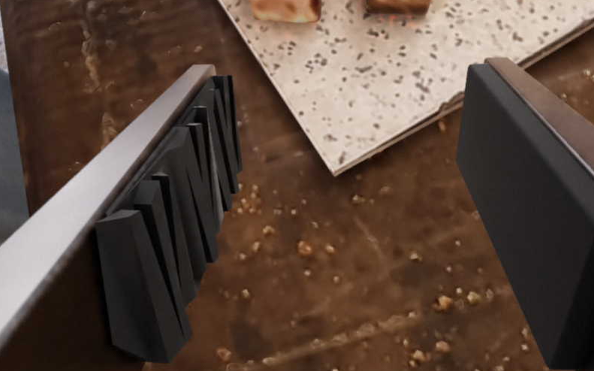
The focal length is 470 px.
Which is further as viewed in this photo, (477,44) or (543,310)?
(477,44)

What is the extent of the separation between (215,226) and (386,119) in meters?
0.151

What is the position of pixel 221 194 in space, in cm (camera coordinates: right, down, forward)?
(-1.2, 0.1, 7.7)

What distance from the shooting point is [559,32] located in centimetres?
21.4

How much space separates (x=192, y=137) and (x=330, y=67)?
0.545ft

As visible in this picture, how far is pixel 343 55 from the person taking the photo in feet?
0.721

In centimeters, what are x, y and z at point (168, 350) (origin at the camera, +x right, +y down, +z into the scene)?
(-1.4, 1.8, 5.1)

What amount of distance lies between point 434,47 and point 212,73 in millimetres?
163

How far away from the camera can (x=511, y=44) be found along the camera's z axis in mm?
214

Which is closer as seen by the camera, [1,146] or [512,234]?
[512,234]

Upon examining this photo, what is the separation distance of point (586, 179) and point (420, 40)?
0.189 m

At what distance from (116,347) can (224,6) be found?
0.213 m

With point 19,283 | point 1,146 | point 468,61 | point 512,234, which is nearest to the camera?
point 19,283

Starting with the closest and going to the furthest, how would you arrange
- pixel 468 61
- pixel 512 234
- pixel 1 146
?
1. pixel 512 234
2. pixel 468 61
3. pixel 1 146

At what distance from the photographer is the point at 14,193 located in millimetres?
339

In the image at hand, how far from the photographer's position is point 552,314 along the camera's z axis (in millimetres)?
47

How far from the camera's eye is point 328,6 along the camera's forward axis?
0.745ft

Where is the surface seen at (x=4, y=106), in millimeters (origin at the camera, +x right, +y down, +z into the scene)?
(-218, -59, 364)

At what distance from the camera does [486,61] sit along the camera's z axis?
0.256ft

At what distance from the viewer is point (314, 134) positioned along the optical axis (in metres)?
0.211

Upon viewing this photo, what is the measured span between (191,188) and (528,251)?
0.042m

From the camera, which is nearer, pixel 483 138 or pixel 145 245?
pixel 145 245

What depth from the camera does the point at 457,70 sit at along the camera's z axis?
213 millimetres
